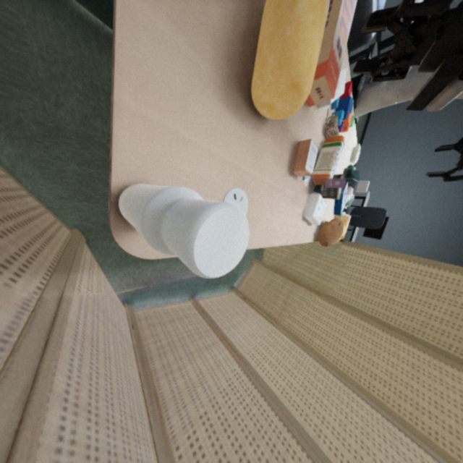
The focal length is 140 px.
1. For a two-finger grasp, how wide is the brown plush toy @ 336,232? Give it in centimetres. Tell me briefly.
Looks like 11.2 centimeters.
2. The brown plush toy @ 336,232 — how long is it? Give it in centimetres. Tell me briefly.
18.5 centimeters, roughly.
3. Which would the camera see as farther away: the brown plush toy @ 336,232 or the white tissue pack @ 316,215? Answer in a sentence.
The more distant is the brown plush toy.
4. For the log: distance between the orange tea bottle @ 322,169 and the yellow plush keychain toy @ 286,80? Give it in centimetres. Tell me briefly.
Straight line: 40.2 centimeters.
